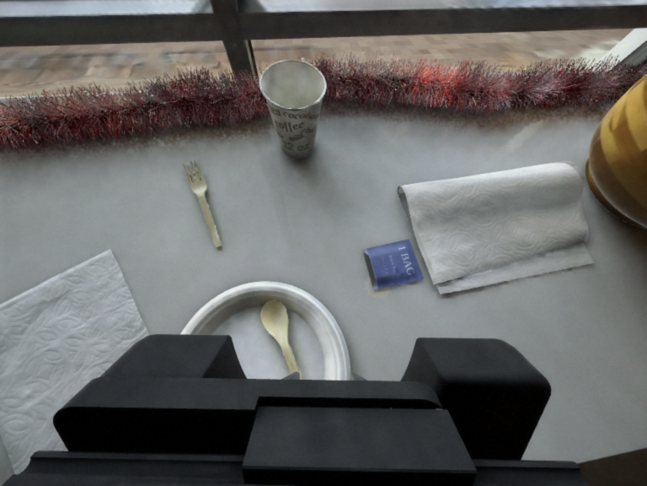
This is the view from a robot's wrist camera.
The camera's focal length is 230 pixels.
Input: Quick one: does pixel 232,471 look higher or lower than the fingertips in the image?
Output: Lower
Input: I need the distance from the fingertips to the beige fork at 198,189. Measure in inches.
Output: 13.6 inches
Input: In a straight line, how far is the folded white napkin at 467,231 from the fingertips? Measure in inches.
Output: 13.2 inches
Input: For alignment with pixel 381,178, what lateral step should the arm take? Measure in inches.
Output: Right: 3.7 inches
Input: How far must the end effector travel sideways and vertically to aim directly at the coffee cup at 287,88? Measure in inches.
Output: Left: 2.3 inches / up: 9.1 inches
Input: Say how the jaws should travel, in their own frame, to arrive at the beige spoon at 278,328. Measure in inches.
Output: Left: 2.5 inches / down: 3.3 inches / forward: 5.7 inches
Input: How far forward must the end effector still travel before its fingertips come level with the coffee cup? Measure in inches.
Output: 11.7 inches
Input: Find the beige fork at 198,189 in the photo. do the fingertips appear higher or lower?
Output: Lower
